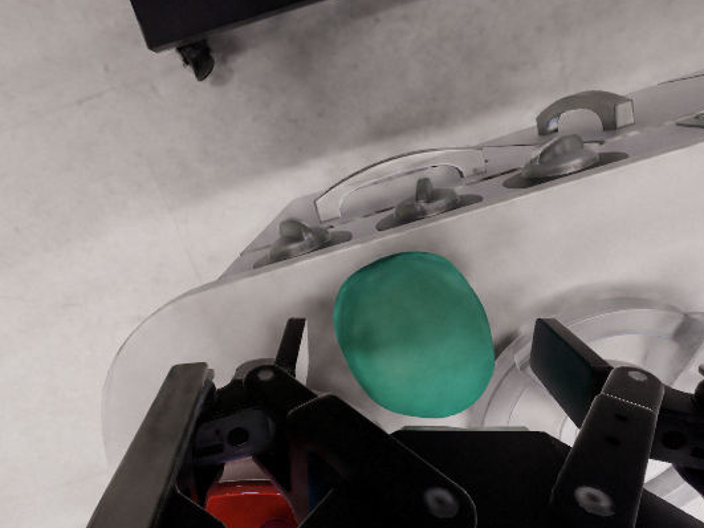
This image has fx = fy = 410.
Which of pixel x=65, y=45 or the toy oven knob seen at x=549, y=161 is the shorter distance from the camera?

The toy oven knob seen at x=549, y=161.

From this vantage point, how far off is the green plushie seen at x=426, y=360? (Unit: centimetres)

~13.9 centimetres.

Compared with pixel x=594, y=199, is pixel x=520, y=498 farther from the camera?

No.

